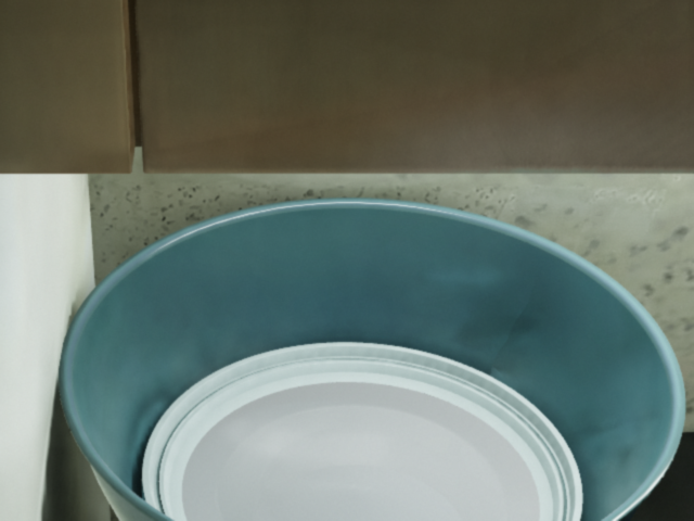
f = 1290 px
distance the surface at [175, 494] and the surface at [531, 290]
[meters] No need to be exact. 0.23 metres
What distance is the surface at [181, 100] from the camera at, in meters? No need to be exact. 0.38 metres
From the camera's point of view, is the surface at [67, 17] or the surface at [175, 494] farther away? The surface at [175, 494]
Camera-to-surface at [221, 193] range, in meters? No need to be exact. 0.74 metres
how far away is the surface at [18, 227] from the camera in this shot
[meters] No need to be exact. 0.48 metres
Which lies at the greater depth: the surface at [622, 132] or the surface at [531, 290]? The surface at [531, 290]
